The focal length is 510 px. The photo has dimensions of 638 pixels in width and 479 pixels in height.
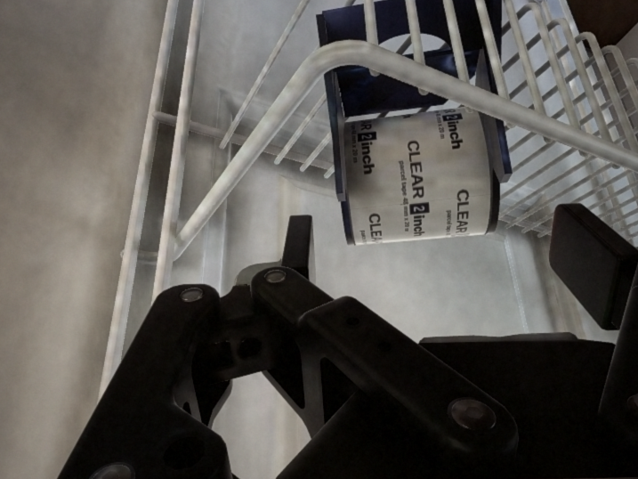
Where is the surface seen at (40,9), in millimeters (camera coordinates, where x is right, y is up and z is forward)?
(-118, 98, 217)

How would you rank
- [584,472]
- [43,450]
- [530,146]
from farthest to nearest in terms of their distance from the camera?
[530,146]
[43,450]
[584,472]

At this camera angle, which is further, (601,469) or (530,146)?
(530,146)

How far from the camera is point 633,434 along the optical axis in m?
0.069

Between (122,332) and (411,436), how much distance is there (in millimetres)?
122

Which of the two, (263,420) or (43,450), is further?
(263,420)

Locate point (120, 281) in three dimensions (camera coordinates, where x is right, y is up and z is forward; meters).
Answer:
(-0.069, -0.015, 0.178)

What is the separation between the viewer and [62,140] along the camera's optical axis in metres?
0.196

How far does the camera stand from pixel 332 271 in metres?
0.232

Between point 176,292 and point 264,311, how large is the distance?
0.79 inches

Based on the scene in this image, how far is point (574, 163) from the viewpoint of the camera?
0.372m

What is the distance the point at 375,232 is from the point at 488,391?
0.367 ft

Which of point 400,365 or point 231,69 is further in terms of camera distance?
point 231,69

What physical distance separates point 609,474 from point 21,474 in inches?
5.87

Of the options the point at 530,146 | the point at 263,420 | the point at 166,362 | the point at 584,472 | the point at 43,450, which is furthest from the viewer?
the point at 530,146

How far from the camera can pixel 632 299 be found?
0.315ft

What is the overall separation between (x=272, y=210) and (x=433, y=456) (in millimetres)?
176

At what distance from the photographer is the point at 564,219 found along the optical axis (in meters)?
0.152

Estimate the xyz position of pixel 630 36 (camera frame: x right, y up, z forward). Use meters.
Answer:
(0.676, 0.439, 1.108)

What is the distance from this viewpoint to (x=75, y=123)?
201 mm

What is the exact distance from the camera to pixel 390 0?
15.6 cm

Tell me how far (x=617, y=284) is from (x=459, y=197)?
65mm

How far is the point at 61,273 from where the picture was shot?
175mm
